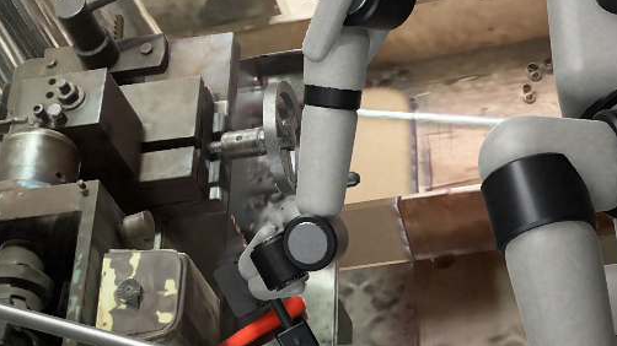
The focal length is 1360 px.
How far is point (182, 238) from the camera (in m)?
1.663
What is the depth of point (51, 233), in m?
1.421
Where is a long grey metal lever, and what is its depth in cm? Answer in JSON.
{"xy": [17, 315], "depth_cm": 119.7}
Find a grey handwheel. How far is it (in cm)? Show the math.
Pixel: (280, 142)
Edges: (275, 184), (283, 79)
Size in pixels = √((283 - 275)² + (184 - 79)²) = 105 px
Real size ≈ 12.8 cm
Depth = focal length · real size / size in pixels = 1360 · 12.8 / 105 = 165.8 cm
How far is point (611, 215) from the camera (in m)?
1.191
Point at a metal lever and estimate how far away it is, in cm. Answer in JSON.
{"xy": [90, 27], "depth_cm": 166.6}
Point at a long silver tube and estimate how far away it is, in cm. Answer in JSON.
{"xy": [369, 113], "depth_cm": 262.7}
